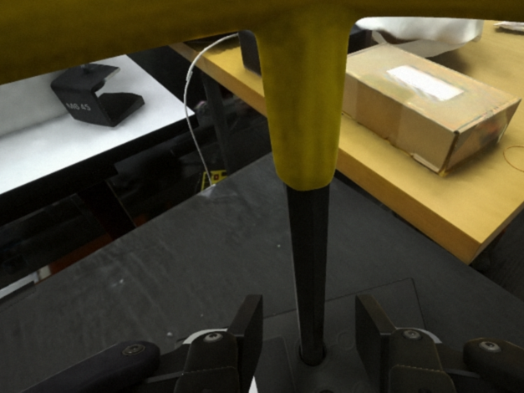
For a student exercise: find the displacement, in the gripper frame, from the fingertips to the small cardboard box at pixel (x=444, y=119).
Right by 10.7cm, up by 10.8cm, forward by 11.6cm
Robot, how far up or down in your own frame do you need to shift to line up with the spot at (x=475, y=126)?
Up by 10.1cm
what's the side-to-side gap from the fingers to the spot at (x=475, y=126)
Right by 13.1cm
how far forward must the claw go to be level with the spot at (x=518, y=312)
7.7cm
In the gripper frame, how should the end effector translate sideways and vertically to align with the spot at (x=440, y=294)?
Right by 9.2cm, down by 2.0cm
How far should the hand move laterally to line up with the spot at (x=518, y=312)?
Right by 14.0cm
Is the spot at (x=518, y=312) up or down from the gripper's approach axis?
Down
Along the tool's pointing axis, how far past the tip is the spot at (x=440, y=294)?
8.6cm
